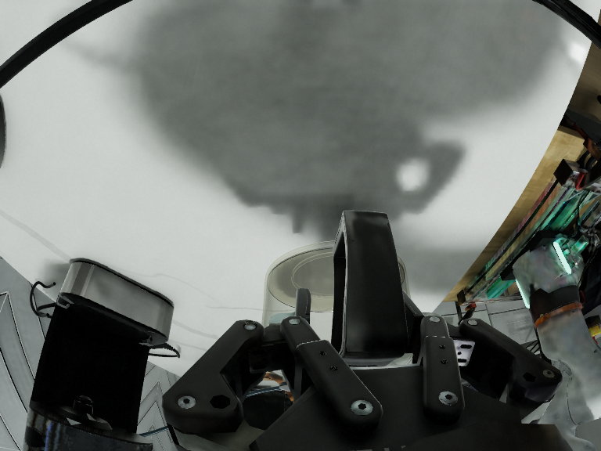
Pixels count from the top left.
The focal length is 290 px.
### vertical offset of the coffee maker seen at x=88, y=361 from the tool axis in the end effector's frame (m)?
down by 0.153 metres

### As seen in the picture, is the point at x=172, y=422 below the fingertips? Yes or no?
yes

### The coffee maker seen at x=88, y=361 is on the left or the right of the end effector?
left

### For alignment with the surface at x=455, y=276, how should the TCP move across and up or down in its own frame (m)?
right by 0.129 metres, down by 0.024 metres

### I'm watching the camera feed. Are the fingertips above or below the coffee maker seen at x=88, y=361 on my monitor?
above

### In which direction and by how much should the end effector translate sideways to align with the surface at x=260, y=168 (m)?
left by 0.052 metres

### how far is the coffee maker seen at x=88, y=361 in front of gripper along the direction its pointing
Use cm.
8.3 centimetres

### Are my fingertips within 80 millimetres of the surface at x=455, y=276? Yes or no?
no

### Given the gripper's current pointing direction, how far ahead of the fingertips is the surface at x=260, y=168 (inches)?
0.4 inches

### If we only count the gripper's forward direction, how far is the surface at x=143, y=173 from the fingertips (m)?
0.010 metres

